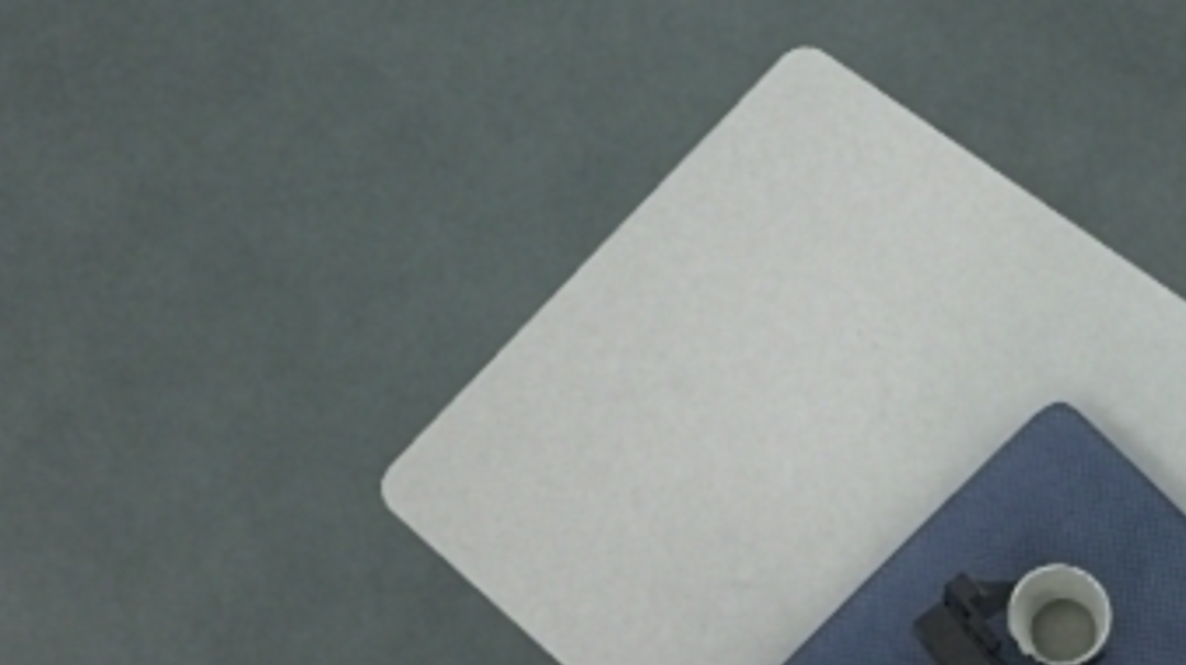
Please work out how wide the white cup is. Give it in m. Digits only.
0.08

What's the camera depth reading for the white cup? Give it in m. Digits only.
1.96

